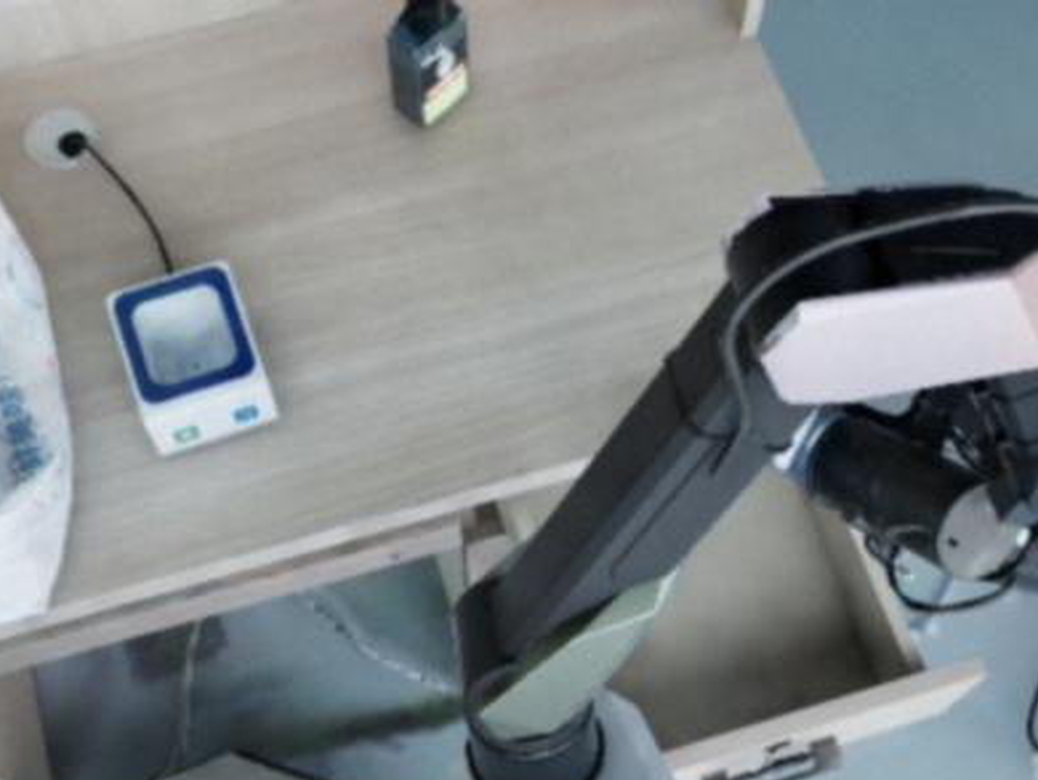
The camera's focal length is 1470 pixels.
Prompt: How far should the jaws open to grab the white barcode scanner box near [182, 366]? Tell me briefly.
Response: For the white barcode scanner box near [182, 366], the width is 3.7 inches.

